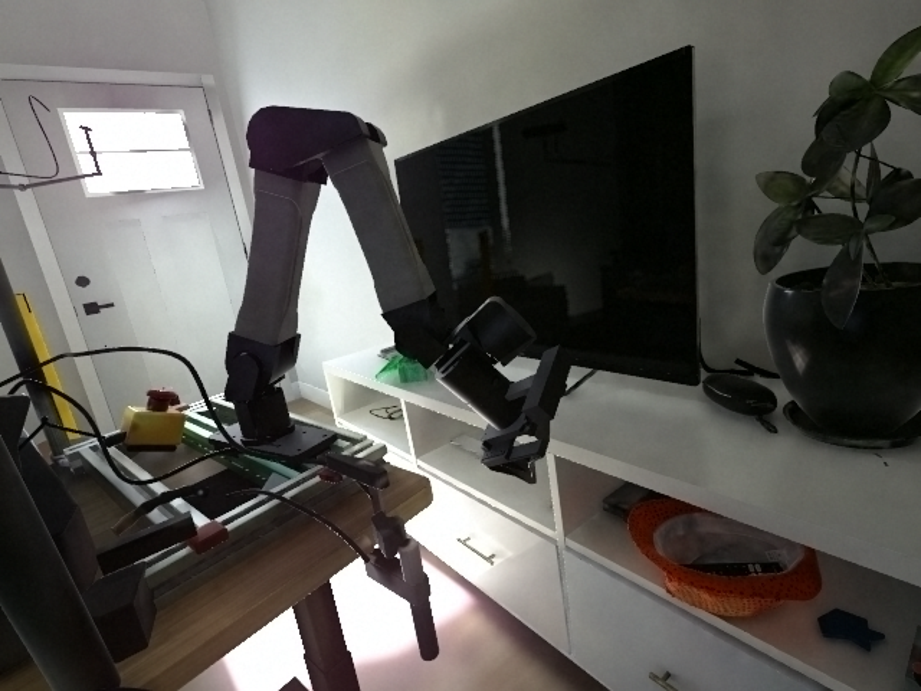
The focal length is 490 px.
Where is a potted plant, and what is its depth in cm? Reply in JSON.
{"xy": [828, 343], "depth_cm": 65.3}
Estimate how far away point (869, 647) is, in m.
0.616
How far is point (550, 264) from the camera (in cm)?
112.4
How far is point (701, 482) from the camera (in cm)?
67.3
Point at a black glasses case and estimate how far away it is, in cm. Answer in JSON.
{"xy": [730, 389], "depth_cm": 85.2}
